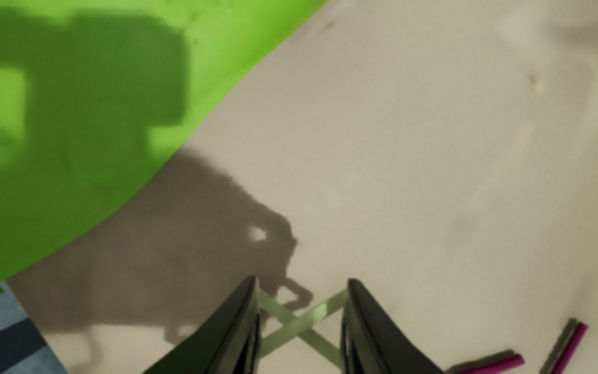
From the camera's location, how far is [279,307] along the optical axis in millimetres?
99

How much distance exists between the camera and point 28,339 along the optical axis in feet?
1.13

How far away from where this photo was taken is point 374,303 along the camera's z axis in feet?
0.26

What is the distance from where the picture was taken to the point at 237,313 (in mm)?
72

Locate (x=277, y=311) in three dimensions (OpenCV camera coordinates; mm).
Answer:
(-7, 43, 99)

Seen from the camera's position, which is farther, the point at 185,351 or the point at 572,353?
the point at 572,353

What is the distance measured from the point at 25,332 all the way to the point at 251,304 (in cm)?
43.8

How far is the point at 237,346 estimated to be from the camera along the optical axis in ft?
0.22

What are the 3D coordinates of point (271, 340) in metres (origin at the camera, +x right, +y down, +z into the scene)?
(-0.009, 0.049, 0.092)

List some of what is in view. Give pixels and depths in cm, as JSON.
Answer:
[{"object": "dark magenta bent strand", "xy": [572, 344], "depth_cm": 13.1}, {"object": "wooden stick star", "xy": [271, 307], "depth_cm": 9.9}]

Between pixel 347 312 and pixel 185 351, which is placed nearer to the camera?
pixel 185 351

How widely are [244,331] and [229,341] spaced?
0.044 ft

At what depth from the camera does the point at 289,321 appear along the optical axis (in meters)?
0.10

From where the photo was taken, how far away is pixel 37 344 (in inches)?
13.84

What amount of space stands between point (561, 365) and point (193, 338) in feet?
0.55

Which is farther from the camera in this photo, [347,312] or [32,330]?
[32,330]

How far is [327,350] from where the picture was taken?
0.09m
